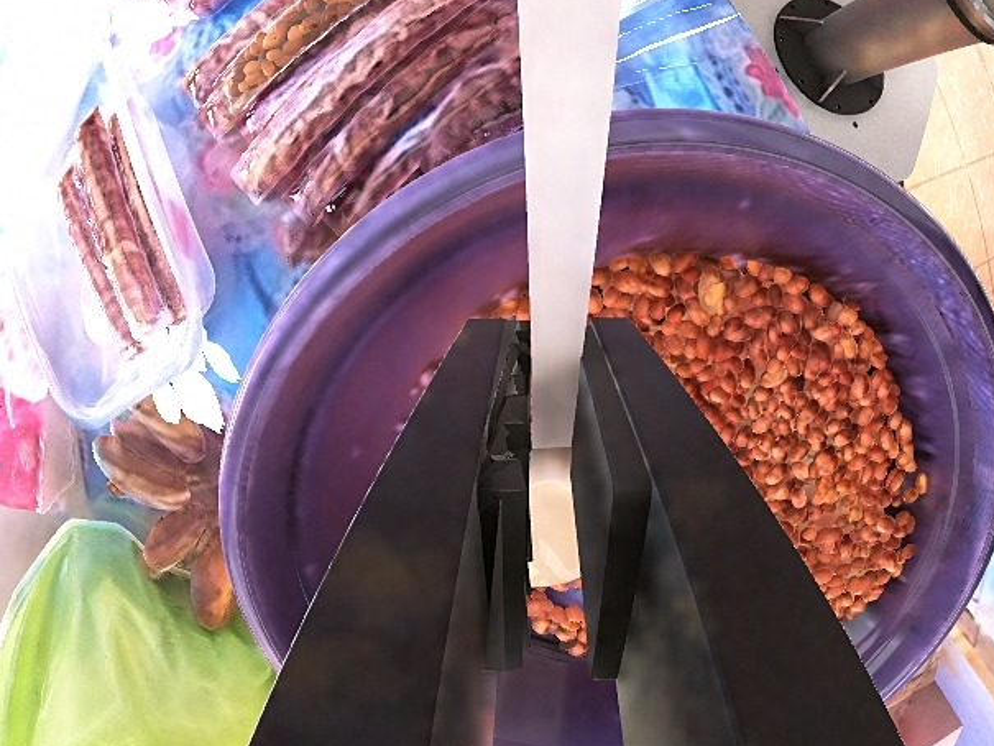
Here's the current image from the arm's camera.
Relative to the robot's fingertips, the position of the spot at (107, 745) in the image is lower.
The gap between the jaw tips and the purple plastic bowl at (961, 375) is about 18 centimetres.
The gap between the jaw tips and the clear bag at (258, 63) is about 19 centimetres.
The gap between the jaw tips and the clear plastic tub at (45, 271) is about 32 centimetres.
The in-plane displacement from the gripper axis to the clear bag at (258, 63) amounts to 12 centimetres to the left and 10 centimetres up.
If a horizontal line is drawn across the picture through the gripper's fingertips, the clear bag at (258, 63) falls above it.
